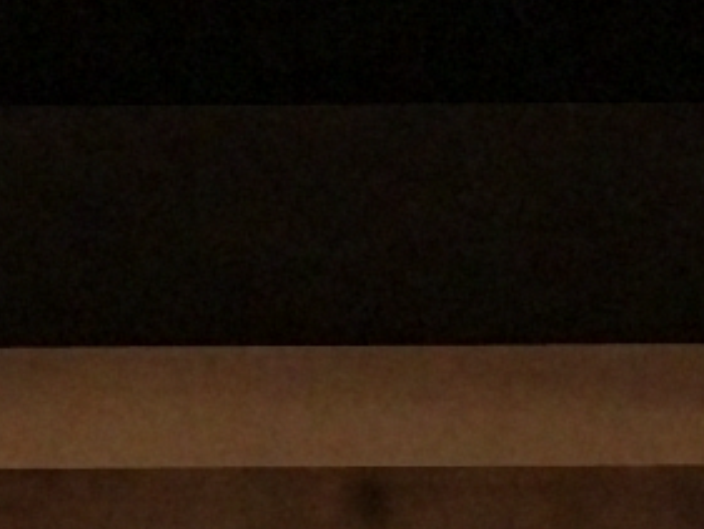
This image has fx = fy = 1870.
Point x=389, y=68 has a depth from the camera of 6.6 in.
Point x=489, y=89 has a depth from the camera of 6.7 in.
Point x=43, y=434 has a depth from the camera of 8.6 in.
Point x=625, y=16 has a depth from the camera of 6.7 in.
Point x=620, y=244 has a depth from the camera of 5.8 in.
Point x=101, y=445 has a depth from the camera of 9.2 in.
